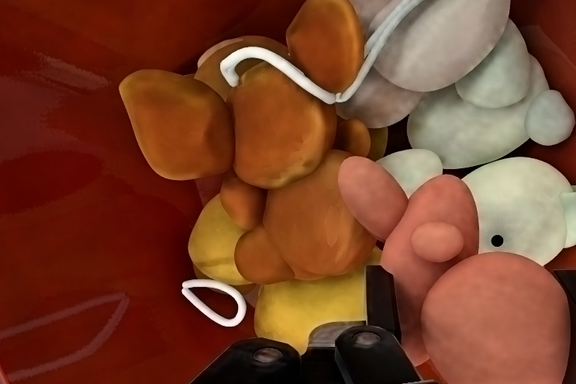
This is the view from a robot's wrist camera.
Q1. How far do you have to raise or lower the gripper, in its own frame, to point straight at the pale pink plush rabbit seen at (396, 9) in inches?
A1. That's 2.8 inches up, gripper frame.

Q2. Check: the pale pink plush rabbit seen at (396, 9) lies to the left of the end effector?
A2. yes

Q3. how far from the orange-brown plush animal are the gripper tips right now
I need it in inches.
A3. It's 2.5 inches.

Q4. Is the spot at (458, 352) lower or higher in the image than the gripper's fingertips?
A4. In the image, the spot at (458, 352) appears lower than the gripper's fingertips.

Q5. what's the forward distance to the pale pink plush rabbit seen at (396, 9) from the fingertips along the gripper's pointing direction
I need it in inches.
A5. It's 1.2 inches.

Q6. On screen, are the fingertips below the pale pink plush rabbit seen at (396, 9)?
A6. Yes.

